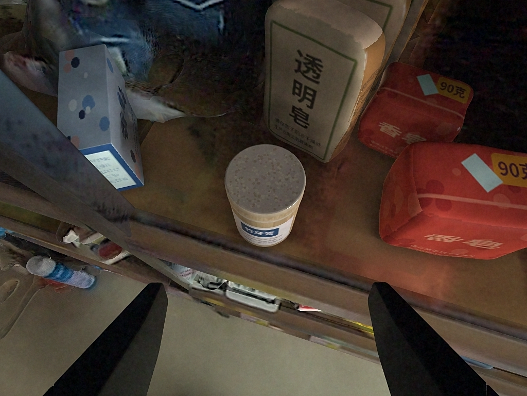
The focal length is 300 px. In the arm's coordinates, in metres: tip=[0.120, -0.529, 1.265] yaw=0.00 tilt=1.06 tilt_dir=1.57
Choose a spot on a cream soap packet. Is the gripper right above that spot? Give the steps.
Cream soap packet: pixel (335, 41)
Spot straight below the gripper: (263, 334)
Offset right in the image ~ 0.038 m
Offset up in the image ~ 0.130 m
Image right, in the arm's axes = (cos(yaw), sin(yaw)) = (cos(0.00), sin(0.00)) = (1.000, 0.000)
Image up, in the arm's axes = (-sin(yaw), cos(yaw)) = (0.000, 1.000)
Move = offset right * image right + offset up * image up = 0.038 * (1.000, 0.000) + 0.130 * (0.000, 1.000) = (0.038, 0.130) m
Target = tip + move = (0.120, -0.529) + (0.038, 0.130) = (0.158, -0.399) m
Distance to move = sqrt(0.038**2 + 0.130**2) = 0.135 m
Lined up (within 0.02 m)? 0.135 >= 0.02, so no
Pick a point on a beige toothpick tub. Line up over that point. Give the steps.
Beige toothpick tub: pixel (261, 238)
Spot straight below the gripper: (263, 334)
Offset right in the image ~ -0.002 m
Offset up in the image ~ 0.049 m
Image right, in the arm's axes = (cos(yaw), sin(yaw)) = (cos(0.00), sin(0.00)) = (1.000, 0.000)
Image up, in the arm's axes = (-sin(yaw), cos(yaw)) = (0.000, 1.000)
Move = offset right * image right + offset up * image up = -0.002 * (1.000, 0.000) + 0.049 * (0.000, 1.000) = (-0.002, 0.049) m
Target = tip + move = (0.120, -0.529) + (-0.002, 0.049) = (0.118, -0.480) m
Distance to move = sqrt((-0.002)**2 + 0.049**2) = 0.049 m
Lined up to begin with (within 0.02 m)? 0.049 >= 0.02, so no
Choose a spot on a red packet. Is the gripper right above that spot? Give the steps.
Red packet: pixel (401, 109)
Spot straight below the gripper: (263, 334)
Offset right in the image ~ 0.098 m
Offset up in the image ~ 0.135 m
Image right, in the arm's axes = (cos(yaw), sin(yaw)) = (cos(0.00), sin(0.00)) = (1.000, 0.000)
Image up, in the arm's axes = (-sin(yaw), cos(yaw)) = (0.000, 1.000)
Move = offset right * image right + offset up * image up = 0.098 * (1.000, 0.000) + 0.135 * (0.000, 1.000) = (0.098, 0.135) m
Target = tip + move = (0.120, -0.529) + (0.098, 0.135) = (0.218, -0.394) m
Distance to move = sqrt(0.098**2 + 0.135**2) = 0.167 m
Lined up (within 0.02 m)? 0.167 >= 0.02, so no
